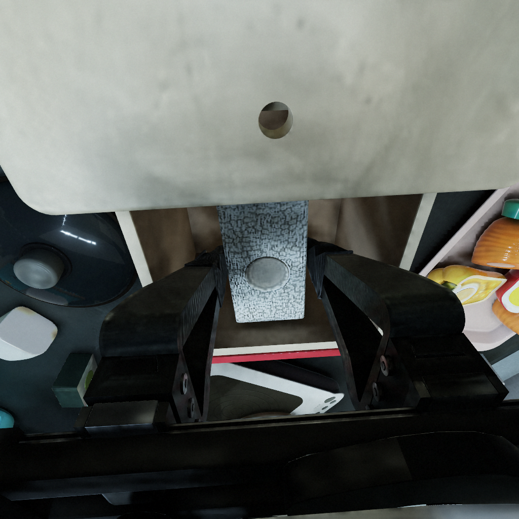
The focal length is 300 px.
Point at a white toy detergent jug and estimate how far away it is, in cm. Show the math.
Location: (19, 338)
Edges: (28, 308), (28, 358)
Span in the image = 358 - 308 = 50 px
Real span ≈ 4.3 cm
Distance from the camera = focal length * real span / span in the image = 300 * 4.3 / 50 = 25.8 cm
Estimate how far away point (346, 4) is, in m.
0.06
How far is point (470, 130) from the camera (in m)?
0.08
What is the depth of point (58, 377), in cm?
27.5
